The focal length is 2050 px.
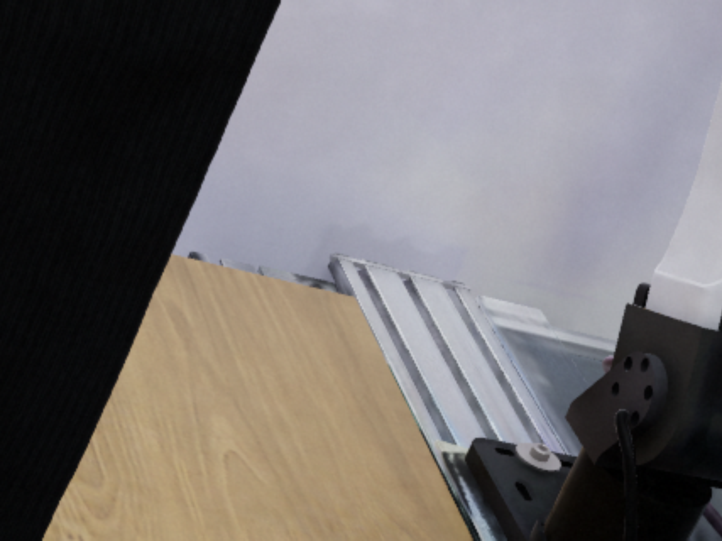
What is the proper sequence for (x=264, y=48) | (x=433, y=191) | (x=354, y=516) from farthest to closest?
(x=433, y=191), (x=264, y=48), (x=354, y=516)

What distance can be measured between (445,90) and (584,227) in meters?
0.140

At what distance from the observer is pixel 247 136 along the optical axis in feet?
3.831

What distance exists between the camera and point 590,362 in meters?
1.206

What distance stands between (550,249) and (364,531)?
374mm

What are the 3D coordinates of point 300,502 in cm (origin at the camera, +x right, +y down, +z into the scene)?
(-2.8, 10.6, 93.6)

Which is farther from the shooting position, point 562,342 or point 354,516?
point 562,342

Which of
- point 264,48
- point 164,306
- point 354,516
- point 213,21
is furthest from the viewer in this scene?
point 264,48

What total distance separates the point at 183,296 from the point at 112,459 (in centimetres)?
18.2

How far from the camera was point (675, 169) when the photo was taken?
1262mm

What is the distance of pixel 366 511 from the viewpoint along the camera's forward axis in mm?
952

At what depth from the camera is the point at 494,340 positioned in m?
1.188

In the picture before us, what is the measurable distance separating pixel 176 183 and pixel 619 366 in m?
0.537

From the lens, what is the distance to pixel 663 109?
1.238 m

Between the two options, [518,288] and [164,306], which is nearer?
[164,306]

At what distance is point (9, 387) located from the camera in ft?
1.251

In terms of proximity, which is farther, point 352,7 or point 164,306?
point 352,7

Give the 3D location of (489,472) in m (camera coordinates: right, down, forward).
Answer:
(0.063, 0.099, 1.000)

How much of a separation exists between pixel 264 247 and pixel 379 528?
30.2 cm

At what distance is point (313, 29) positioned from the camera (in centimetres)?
114.6

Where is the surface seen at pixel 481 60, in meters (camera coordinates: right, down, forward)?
(0.070, -0.122, 1.186)

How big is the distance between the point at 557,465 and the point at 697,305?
0.186 metres

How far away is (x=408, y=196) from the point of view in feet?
3.995
